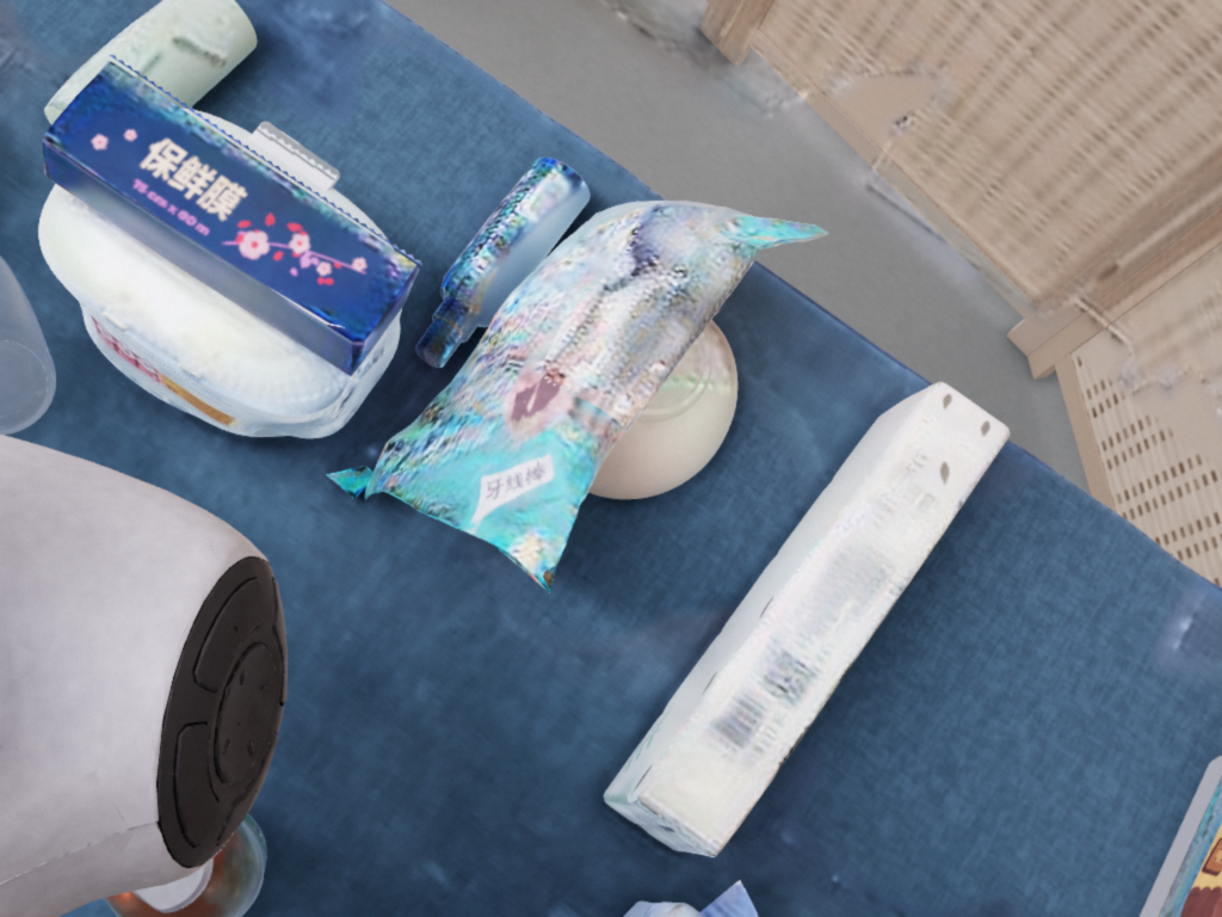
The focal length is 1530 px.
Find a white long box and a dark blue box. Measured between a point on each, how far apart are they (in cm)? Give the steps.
White long box: pixel (857, 517), depth ≈ 76.2 cm
Dark blue box: pixel (214, 213), depth ≈ 64.9 cm
Difference across the image ≈ 31.9 cm
Depth difference = 76.2 − 64.9 = 11.3 cm
Straight-line distance = √(difference across the image² + depth difference²) = √(31.9² + 11.3²) = 33.8 cm
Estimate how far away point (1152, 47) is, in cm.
134.6
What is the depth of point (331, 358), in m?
0.674
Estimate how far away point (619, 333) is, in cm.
71.8
